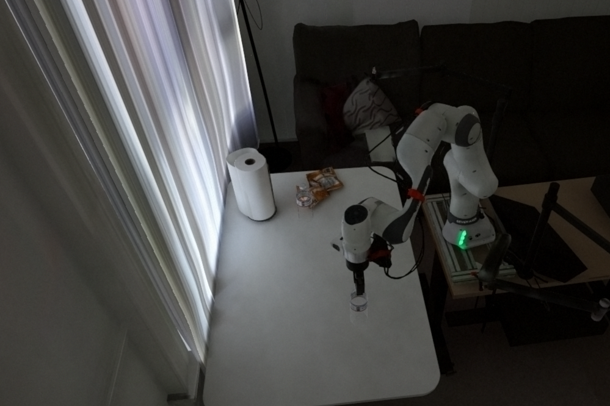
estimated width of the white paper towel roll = 0.16 m
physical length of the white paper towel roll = 0.31 m
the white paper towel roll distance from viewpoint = 2.00 m
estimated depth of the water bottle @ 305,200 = 2.06 m
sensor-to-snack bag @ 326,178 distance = 2.31 m
